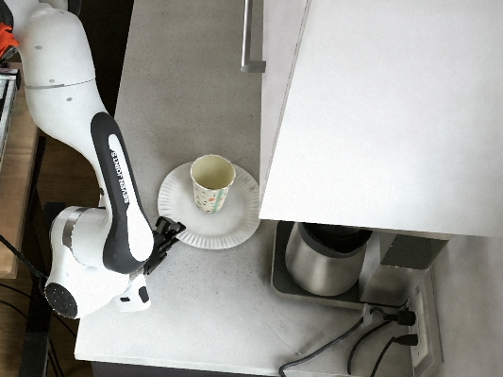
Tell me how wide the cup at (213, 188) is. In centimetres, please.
8 centimetres

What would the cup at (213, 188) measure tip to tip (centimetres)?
12 centimetres

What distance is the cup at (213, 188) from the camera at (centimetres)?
154 centimetres

